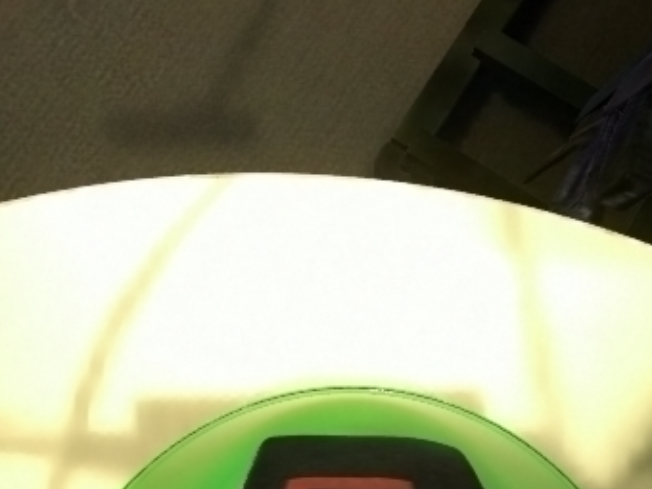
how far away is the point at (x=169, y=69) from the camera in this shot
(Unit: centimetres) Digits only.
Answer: 103.8
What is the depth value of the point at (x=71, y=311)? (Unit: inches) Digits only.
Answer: 8.1
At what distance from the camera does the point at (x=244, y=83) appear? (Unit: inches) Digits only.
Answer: 40.1
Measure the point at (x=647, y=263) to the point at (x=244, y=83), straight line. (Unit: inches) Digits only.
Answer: 38.1
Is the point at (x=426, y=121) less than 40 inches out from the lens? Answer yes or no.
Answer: yes
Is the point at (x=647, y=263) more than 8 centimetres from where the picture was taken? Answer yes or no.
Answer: yes
